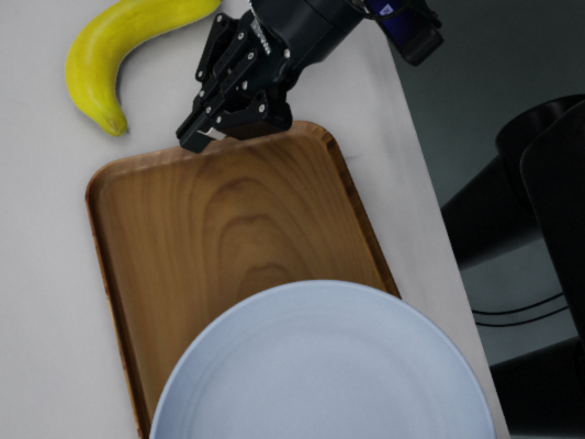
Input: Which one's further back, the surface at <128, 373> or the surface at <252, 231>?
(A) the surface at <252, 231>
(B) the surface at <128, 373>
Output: (A)
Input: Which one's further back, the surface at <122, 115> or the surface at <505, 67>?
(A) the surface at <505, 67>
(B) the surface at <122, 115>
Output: (A)
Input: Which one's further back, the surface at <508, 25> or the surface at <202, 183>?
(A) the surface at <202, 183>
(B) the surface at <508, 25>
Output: (B)
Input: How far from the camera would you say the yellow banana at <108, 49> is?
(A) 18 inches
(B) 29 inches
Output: (A)
